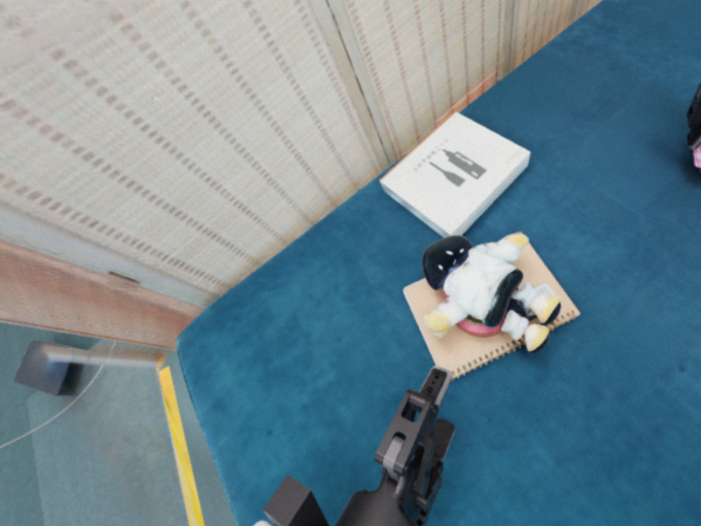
In the real scene, the white cardboard box at (461, 146) and the spot at (696, 461) are separated by 20in, point to point.
The white cardboard box at (461, 146) lies at roughly 21in from the camera.
Comparing the spot at (451, 119) and the spot at (632, 292), the more distant object is the spot at (451, 119).
The spot at (416, 62) is at a depth of 24in.
Checking the spot at (696, 461) against the spot at (622, 193), the farther from the camera turns out to be the spot at (622, 193).
distance from the spot at (477, 464) to the spot at (622, 193) is roughly 18in
The depth of the spot at (653, 252) is 15in.
